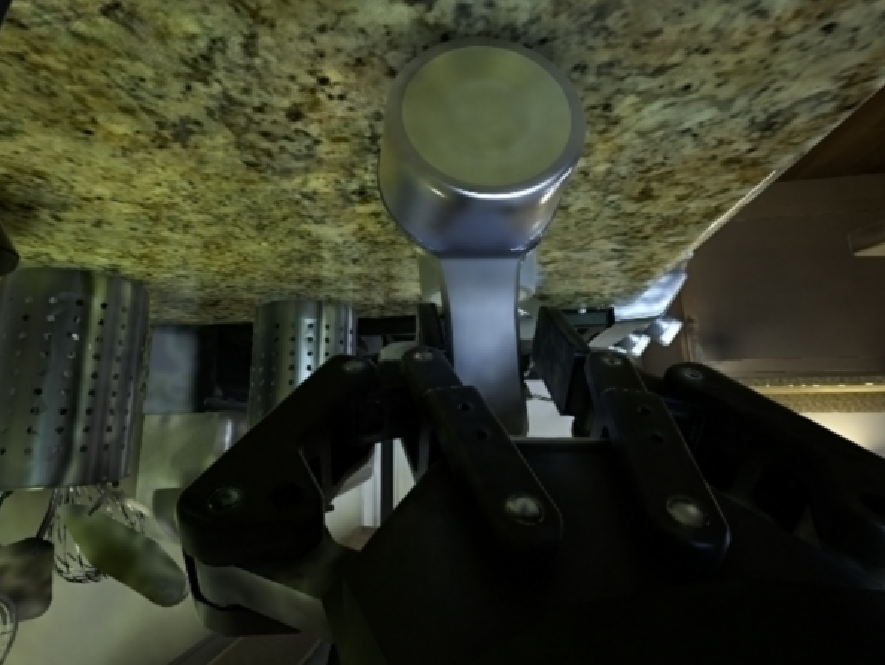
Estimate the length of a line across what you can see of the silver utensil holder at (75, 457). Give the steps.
Physical size ≈ 17.8 cm
Edge pixels: (43, 488), (69, 268)
Size in pixels = √((69 - 43)² + (488 - 268)²) = 222 px
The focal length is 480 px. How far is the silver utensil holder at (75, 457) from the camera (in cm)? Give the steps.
Depth = focal length · physical size / size in pixels = 480 · 17.8 / 222 = 38.5 cm
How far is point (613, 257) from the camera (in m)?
0.392
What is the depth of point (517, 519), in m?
0.070
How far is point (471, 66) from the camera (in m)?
0.160
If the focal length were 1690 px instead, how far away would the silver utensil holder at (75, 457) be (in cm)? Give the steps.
Depth = focal length · physical size / size in pixels = 1690 · 17.8 / 222 = 135.5 cm
